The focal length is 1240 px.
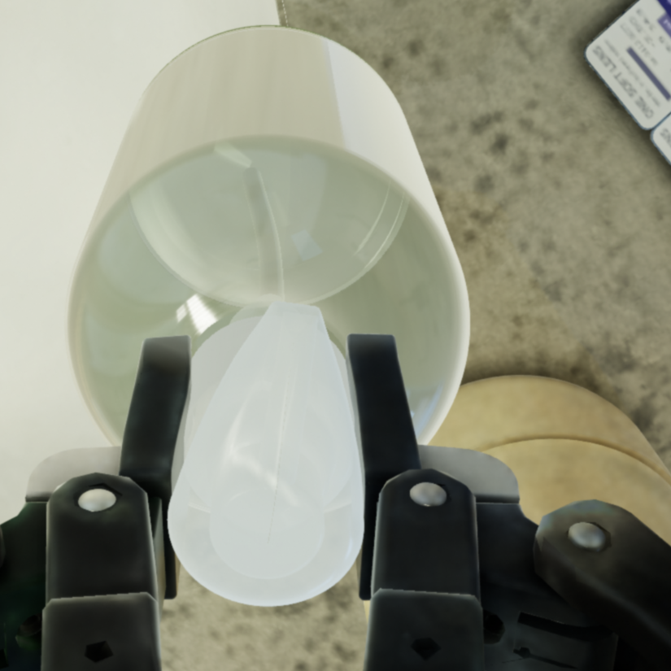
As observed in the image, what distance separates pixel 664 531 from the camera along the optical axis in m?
0.289

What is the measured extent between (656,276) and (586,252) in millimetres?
22

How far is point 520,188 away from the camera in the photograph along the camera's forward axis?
348 millimetres

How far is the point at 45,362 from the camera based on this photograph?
1.545ft

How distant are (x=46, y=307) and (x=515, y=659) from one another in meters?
0.348

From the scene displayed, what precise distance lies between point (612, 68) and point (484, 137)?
3.8cm

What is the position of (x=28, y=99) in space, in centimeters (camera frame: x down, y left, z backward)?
(-8.8, 11.5, -45.5)

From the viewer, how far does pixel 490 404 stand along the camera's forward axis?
1.132ft

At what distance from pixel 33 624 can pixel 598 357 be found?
0.247 metres

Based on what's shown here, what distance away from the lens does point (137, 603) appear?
5.01 inches

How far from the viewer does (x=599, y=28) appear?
0.333 metres

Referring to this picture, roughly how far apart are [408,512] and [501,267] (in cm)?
21.5

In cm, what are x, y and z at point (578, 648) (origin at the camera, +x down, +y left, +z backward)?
(3.7, -2.9, -15.0)

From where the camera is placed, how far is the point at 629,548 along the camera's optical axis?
0.145 meters

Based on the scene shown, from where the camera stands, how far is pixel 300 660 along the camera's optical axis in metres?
0.401

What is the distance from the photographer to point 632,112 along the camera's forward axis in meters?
0.332

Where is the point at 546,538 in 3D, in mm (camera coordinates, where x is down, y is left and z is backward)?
(24, -24, -145)
